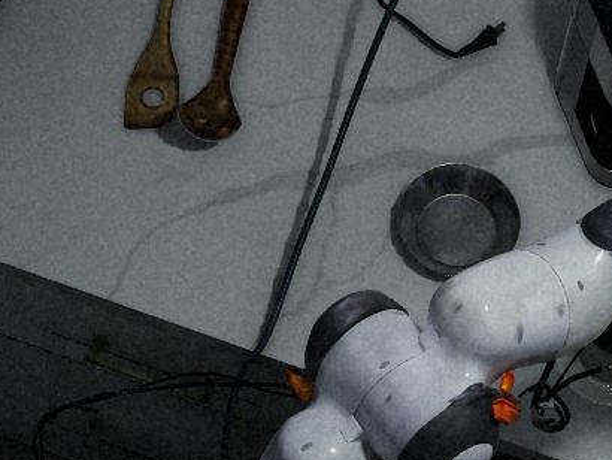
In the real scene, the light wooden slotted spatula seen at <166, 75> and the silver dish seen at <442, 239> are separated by 1.2 ft, point to point.
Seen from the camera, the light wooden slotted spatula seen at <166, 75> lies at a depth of 15.3 ft.
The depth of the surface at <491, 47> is 15.5 ft.
